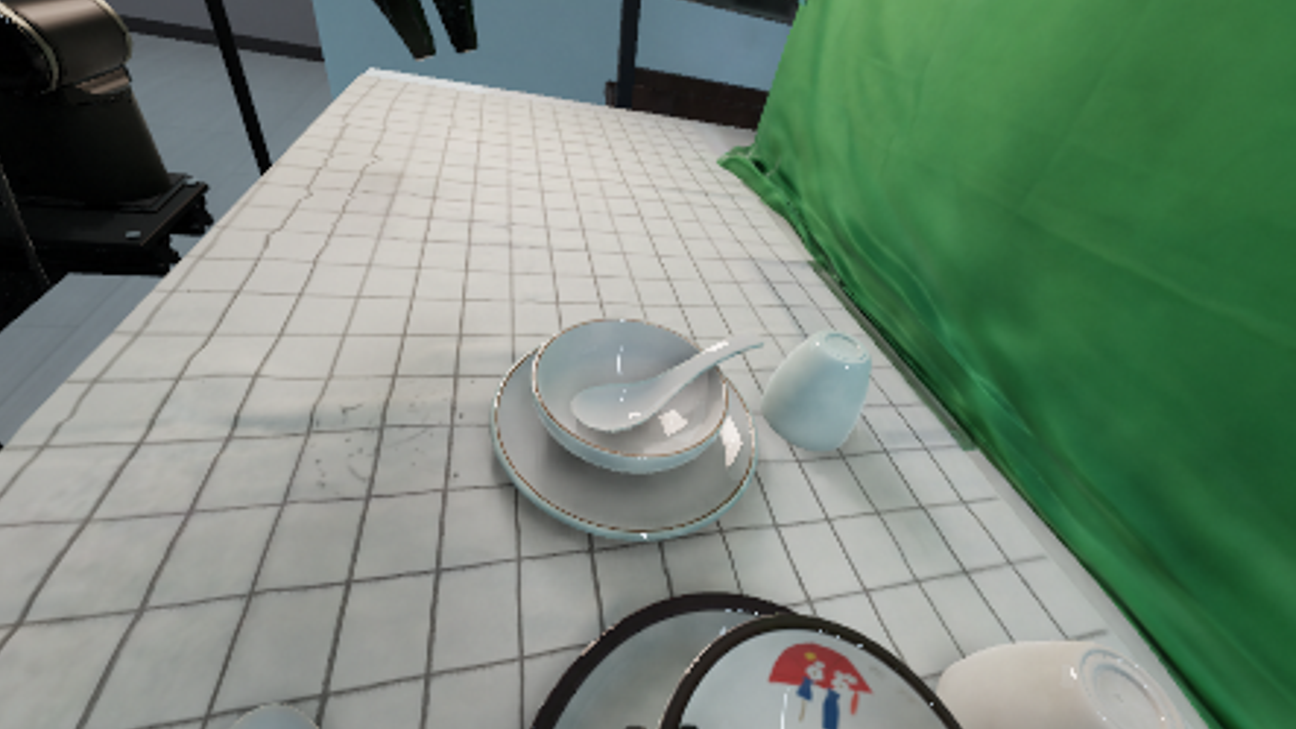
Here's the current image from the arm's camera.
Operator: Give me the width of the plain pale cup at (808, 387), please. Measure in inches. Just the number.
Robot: 2.6
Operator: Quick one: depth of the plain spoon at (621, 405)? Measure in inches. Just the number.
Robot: 13.2
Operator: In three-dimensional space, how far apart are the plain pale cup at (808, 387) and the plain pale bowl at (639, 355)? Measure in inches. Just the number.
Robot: 4.9
